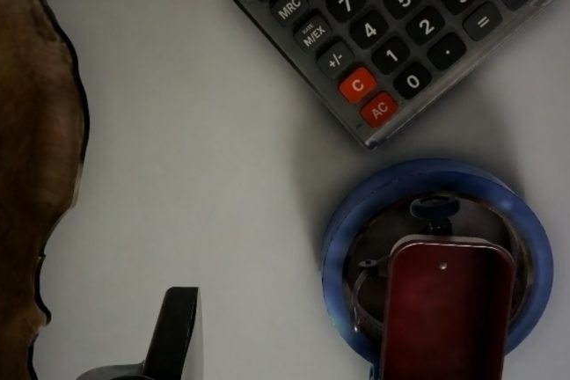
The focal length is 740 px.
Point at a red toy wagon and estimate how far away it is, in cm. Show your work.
Location: (454, 279)
Endpoints: (353, 288), (513, 288)
Span in the image = 513 - 353 = 160 px
True span ≈ 6.3 cm
Depth = focal length · true span / span in the image = 740 · 6.3 / 160 = 29.1 cm
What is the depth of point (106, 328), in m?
0.361
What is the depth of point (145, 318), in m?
0.358
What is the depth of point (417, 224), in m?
0.336
